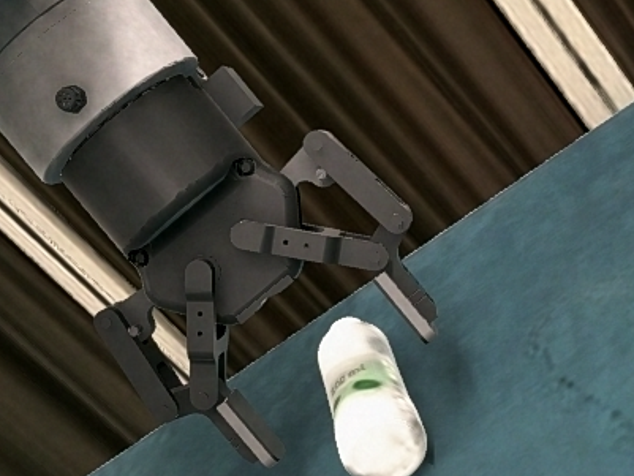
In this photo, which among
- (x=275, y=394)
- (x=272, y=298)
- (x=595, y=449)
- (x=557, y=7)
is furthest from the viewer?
(x=272, y=298)

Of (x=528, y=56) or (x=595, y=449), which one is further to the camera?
(x=528, y=56)

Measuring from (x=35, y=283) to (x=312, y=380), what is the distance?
1.686 feet

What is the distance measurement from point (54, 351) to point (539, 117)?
0.523 metres

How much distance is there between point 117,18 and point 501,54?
0.605 meters

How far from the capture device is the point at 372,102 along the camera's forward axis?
100.3 cm

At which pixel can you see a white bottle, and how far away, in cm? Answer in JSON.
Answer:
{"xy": [367, 364], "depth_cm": 48.9}

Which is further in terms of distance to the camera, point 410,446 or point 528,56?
point 528,56

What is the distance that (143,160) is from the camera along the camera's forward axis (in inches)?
17.53

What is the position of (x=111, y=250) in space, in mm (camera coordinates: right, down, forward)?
(-201, 13, 1049)

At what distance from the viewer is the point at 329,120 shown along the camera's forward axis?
101.0cm

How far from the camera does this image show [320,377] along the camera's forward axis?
58.9cm

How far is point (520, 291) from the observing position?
51.1 cm

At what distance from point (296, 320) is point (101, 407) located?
21.4 centimetres

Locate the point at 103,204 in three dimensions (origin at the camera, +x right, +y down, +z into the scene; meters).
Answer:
(-0.091, -0.014, 0.457)

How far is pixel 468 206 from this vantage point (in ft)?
3.460

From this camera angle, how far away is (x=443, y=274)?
0.577 m

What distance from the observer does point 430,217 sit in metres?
1.055
